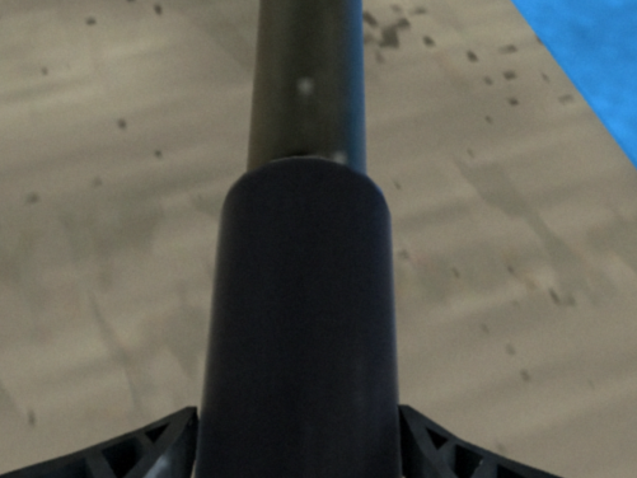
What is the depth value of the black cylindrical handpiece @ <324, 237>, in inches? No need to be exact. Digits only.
5
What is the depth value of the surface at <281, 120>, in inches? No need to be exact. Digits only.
6
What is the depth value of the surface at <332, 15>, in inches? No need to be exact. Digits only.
6
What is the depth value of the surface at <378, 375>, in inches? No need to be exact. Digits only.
4
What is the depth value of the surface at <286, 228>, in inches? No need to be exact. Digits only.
5
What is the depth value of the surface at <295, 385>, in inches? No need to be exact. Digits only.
4
